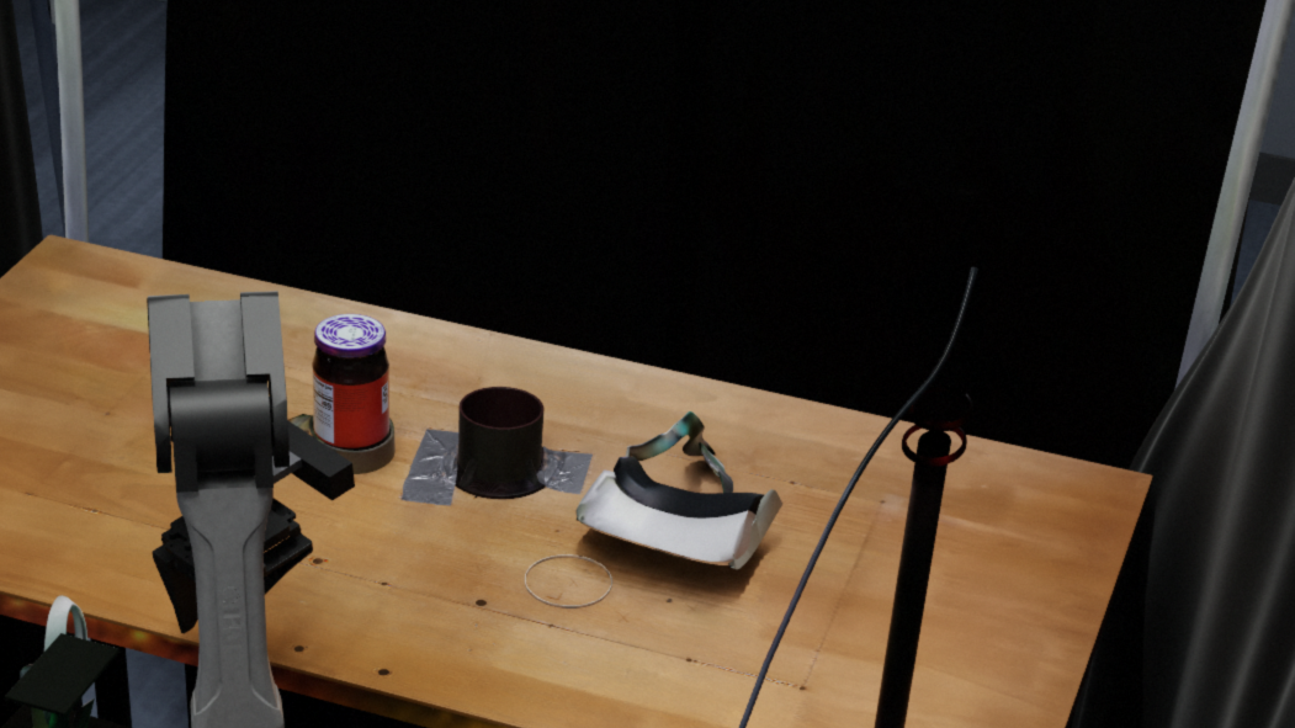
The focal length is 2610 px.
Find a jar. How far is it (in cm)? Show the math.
Location: (346, 412)
Edges: (313, 399), (389, 398)
Size in pixels = sqrt((389 - 313)^2 + (399 - 398)^2) = 76 px
True size ≈ 7.1 cm
Depth = focal length * true size / size in pixels = 2610 * 7.1 / 76 = 243.8 cm
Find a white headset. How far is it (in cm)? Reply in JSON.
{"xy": [615, 493], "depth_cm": 235.8}
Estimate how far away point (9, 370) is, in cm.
260.1
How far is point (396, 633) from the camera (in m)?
2.278
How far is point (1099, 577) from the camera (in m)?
2.370
